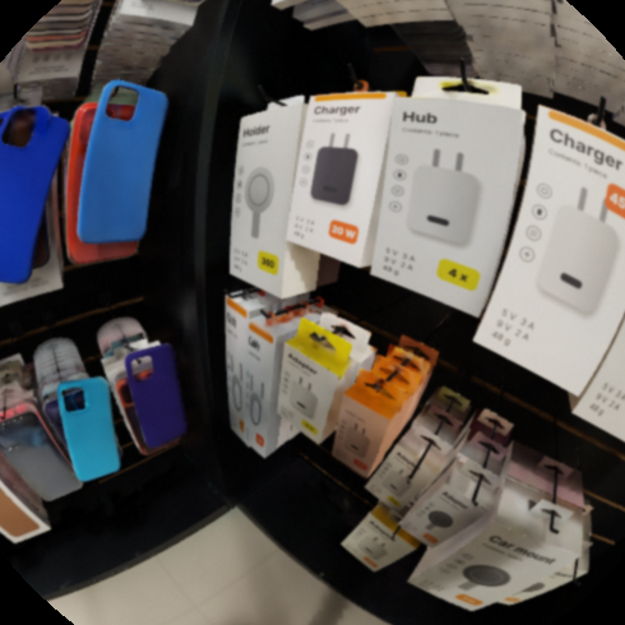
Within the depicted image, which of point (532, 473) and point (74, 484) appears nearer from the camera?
point (532, 473)

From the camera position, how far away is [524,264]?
10.6 centimetres

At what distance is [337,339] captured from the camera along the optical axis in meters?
0.232

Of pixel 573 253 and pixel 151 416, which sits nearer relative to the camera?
pixel 573 253

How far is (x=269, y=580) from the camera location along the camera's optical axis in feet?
1.392

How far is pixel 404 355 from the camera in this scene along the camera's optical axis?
0.241 metres

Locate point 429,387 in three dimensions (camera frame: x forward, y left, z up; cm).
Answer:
(43.3, -20.2, -13.0)

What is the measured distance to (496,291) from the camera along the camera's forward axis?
0.119 meters

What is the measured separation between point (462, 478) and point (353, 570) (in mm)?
547

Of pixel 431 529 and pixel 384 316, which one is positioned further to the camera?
pixel 384 316

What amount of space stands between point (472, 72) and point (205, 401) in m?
0.599

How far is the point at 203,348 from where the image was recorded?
34.4cm

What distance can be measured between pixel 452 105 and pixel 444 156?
0.104 ft

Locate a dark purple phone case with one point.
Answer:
[151,392]

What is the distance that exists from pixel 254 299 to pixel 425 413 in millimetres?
253

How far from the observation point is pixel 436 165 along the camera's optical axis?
0.126 meters

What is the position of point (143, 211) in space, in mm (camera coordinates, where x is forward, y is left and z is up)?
(217, 164, 97)

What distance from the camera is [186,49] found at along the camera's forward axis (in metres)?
0.208
